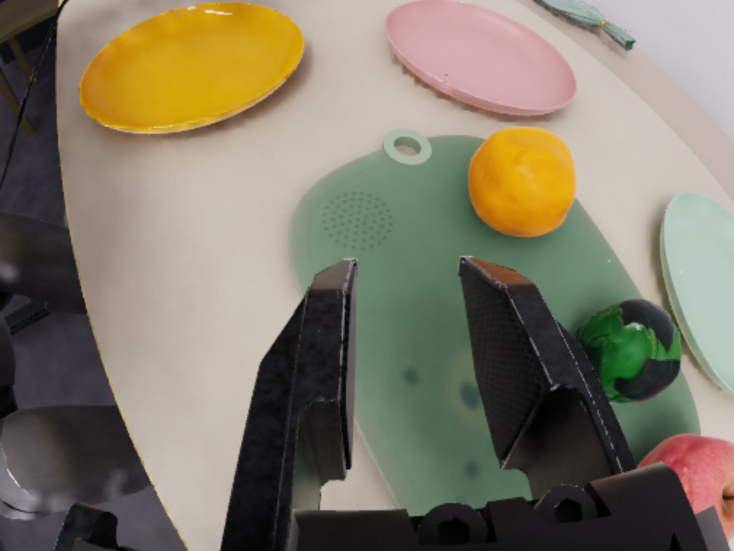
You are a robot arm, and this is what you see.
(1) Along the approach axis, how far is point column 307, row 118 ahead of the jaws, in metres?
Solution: Roughly 0.194 m.
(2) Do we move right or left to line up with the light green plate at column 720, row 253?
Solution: Right for the light green plate at column 720, row 253.
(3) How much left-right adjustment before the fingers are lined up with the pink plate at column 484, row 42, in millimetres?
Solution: Something like 117 mm right.
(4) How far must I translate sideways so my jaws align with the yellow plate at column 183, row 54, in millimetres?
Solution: That's 170 mm left.
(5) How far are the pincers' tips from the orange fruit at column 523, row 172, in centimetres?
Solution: The orange fruit at column 523, row 172 is 11.0 cm away.
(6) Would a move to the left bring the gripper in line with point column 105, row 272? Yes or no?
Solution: Yes.
